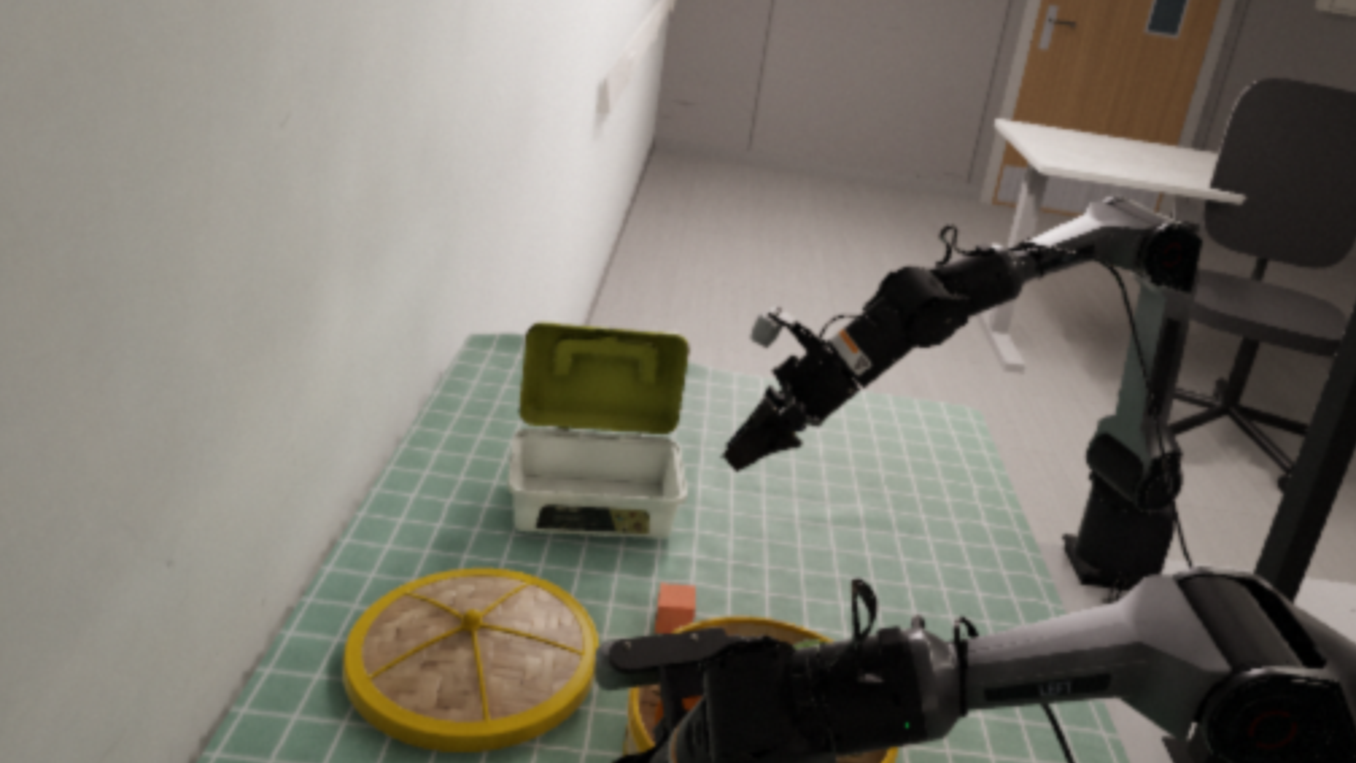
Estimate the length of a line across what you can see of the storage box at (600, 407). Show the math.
True size: about 23.1 cm
Opposite edges: (594, 533), (605, 326)
Size in the image = sqrt((605 - 594)^2 + (533 - 326)^2) = 207 px
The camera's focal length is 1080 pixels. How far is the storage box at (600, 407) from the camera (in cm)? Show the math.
Depth = focal length * true size / size in the image = 1080 * 23.1 / 207 = 120.5 cm
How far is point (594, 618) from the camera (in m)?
1.033
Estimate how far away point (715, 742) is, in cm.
55.8
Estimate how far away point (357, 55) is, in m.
0.976
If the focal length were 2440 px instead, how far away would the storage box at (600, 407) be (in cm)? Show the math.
Depth = focal length * true size / size in the image = 2440 * 23.1 / 207 = 272.3 cm
